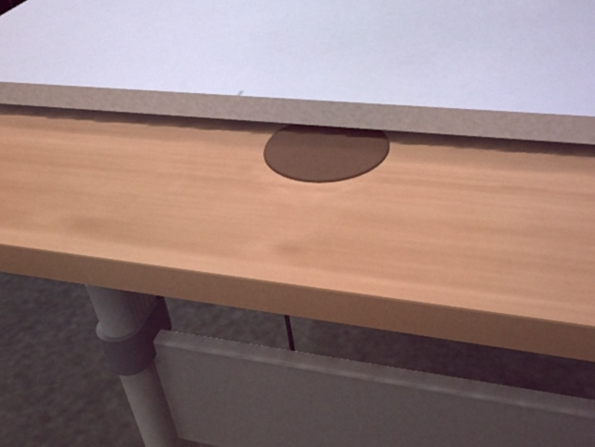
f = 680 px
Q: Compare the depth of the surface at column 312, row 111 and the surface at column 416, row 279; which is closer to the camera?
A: the surface at column 416, row 279
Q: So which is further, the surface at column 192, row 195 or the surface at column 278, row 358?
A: the surface at column 278, row 358
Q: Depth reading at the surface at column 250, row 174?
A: about 12.0 inches
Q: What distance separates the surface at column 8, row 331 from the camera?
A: about 45.8 inches
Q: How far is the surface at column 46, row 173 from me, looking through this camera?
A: about 12.7 inches
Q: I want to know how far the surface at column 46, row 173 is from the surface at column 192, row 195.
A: about 3.1 inches
